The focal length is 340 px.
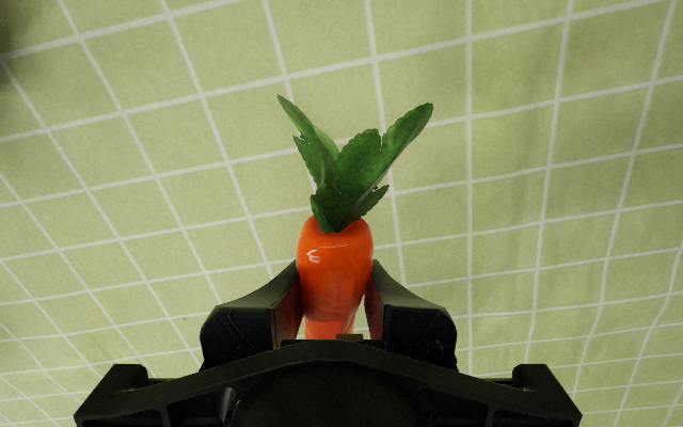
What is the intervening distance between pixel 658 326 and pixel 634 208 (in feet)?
0.411

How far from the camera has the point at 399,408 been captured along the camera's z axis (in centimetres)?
8.3

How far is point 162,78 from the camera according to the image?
0.588ft

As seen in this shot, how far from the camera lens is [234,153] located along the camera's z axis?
20.0 centimetres

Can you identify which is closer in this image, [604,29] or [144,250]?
[604,29]

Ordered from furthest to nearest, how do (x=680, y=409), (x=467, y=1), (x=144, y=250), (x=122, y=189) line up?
(x=680, y=409)
(x=144, y=250)
(x=122, y=189)
(x=467, y=1)

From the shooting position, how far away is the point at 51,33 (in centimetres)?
16.7

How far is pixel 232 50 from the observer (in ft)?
0.564

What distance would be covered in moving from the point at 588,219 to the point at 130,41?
28.7 centimetres

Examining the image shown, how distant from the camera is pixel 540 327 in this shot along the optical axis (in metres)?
0.266

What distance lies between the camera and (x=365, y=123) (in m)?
0.190

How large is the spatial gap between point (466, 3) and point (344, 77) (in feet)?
0.219

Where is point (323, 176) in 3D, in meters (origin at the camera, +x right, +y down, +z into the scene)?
(-0.007, -0.015, 0.141)

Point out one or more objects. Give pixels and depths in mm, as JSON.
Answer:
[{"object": "orange carrot", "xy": [342, 234], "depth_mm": 144}]

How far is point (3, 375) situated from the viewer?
12.27 inches

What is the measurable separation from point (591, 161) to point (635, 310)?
138 millimetres

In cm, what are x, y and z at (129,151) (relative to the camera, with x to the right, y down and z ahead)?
(-12.6, -3.7, 20.0)

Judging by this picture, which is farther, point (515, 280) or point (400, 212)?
point (515, 280)
